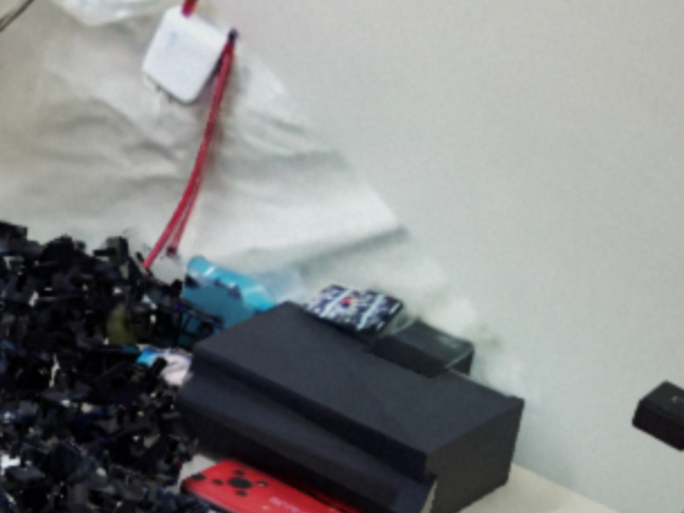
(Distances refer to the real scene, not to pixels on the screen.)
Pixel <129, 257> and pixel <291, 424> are 0.3 meters apart.
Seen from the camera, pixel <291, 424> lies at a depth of 3.9 meters.
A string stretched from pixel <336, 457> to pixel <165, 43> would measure 0.4 meters.
